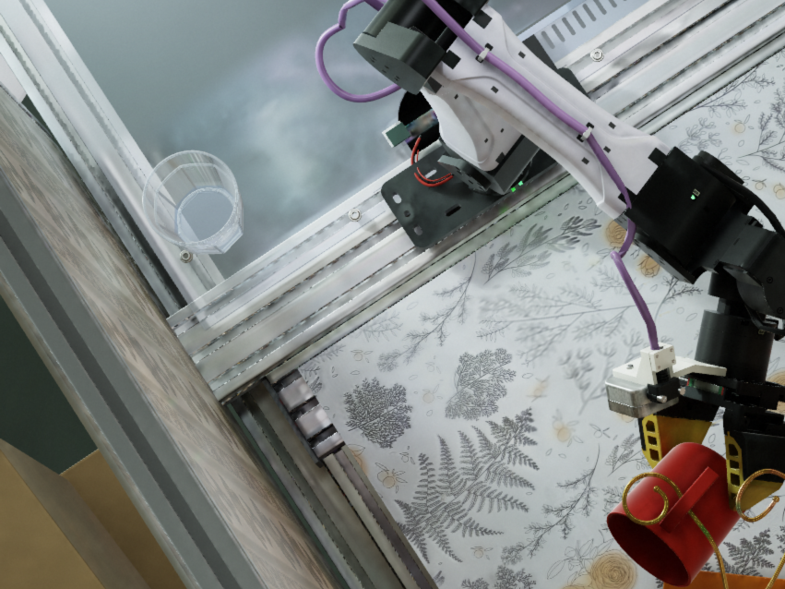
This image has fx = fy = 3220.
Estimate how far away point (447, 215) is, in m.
2.853
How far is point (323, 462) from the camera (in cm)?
286.5
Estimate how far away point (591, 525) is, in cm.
279.2
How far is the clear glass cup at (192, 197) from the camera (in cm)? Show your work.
True span ≈ 8.9 cm
Edges: (192, 150), (192, 252)
Span in pixels = 252 − 150 = 102 px
Depth = focal length × true span / span in pixels = 3220 × 8.9 / 102 = 281.0 cm
